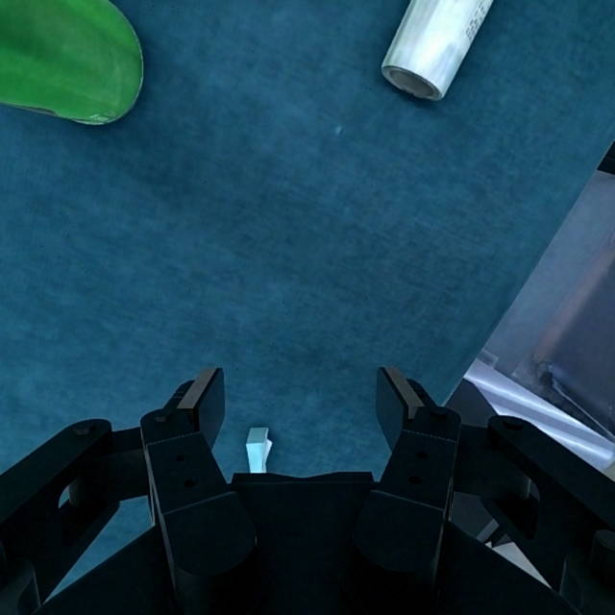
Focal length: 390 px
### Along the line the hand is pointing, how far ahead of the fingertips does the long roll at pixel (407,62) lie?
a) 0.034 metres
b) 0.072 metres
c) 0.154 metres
b)

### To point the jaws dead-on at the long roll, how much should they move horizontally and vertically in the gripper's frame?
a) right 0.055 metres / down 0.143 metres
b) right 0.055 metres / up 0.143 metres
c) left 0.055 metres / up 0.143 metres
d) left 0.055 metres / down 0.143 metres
b)

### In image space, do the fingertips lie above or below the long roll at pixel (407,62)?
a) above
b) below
b)

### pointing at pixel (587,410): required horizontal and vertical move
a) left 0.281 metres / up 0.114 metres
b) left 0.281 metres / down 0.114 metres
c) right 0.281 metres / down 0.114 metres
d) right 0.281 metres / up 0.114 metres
c)

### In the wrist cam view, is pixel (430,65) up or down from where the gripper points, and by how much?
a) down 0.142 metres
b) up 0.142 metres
b)

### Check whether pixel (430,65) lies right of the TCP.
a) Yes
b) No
a)

